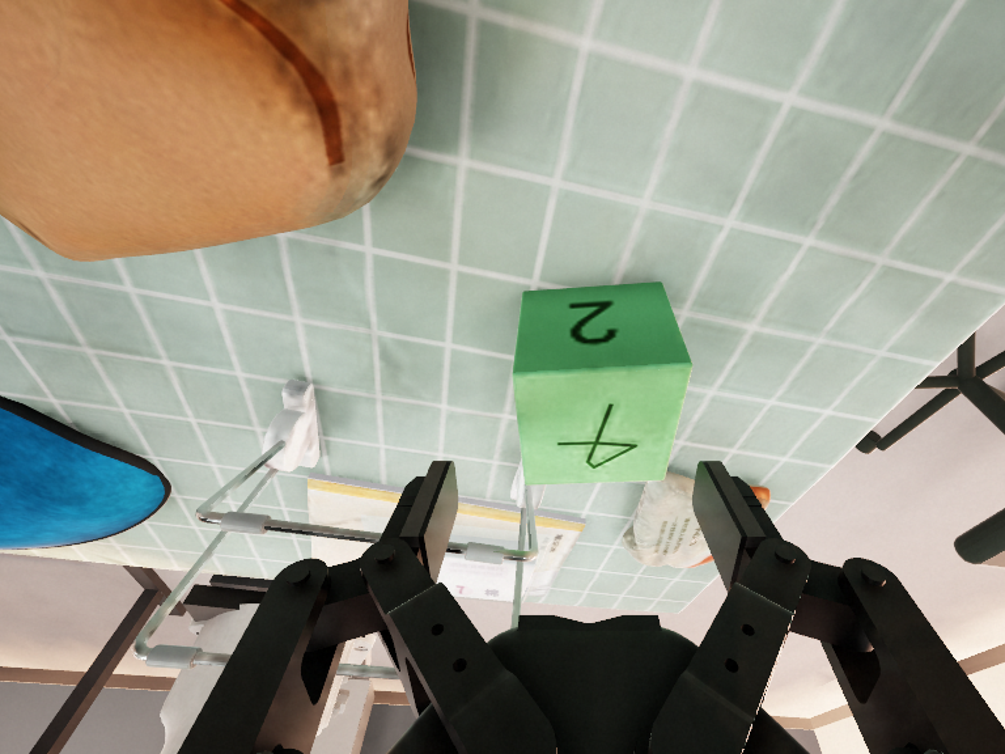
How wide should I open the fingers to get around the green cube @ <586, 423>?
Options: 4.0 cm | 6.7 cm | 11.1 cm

6.7 cm

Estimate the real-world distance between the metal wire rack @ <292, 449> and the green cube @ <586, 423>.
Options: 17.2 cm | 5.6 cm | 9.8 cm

17.2 cm

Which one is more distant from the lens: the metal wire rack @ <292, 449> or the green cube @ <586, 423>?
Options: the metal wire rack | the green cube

the metal wire rack

